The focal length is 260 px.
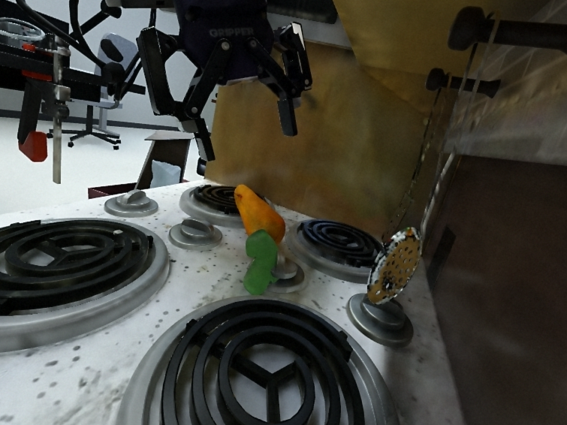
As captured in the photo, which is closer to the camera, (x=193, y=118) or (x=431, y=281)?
(x=193, y=118)

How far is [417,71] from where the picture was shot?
0.296 meters

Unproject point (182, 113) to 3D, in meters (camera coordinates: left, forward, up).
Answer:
(0.081, 0.200, 0.081)

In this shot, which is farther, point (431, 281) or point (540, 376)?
point (431, 281)

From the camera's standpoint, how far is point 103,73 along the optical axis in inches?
8.43

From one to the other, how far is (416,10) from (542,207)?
15.3 centimetres

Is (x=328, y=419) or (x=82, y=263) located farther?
(x=82, y=263)

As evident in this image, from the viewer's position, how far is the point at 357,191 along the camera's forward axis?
37.3cm

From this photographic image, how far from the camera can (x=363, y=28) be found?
21.4 cm

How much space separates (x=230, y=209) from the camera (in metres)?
0.326

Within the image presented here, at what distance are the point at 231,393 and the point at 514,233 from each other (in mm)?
178

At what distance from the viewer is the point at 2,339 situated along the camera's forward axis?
13.8cm

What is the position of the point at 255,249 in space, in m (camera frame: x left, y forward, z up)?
(0.023, 0.226, -0.029)

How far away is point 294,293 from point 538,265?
16.0 cm

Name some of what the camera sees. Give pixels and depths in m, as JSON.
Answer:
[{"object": "hanging strainer", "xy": [375, 268], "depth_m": 0.162}, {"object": "toy carrot", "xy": [272, 225], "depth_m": 0.264}, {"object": "hob knob", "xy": [136, 200], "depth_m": 0.303}]

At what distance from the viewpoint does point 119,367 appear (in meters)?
0.144

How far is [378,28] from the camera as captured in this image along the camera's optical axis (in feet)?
0.672

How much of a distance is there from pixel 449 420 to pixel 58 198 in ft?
6.289
